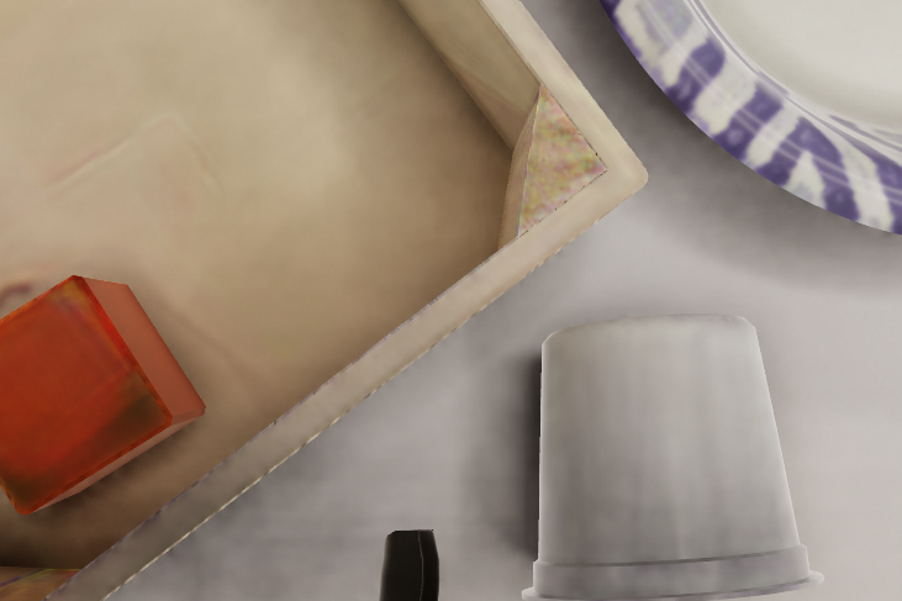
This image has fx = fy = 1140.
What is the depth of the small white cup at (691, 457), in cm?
18.9
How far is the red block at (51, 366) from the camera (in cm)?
18.2
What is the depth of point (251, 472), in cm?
15.4
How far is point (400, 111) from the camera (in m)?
0.21
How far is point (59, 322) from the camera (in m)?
0.18
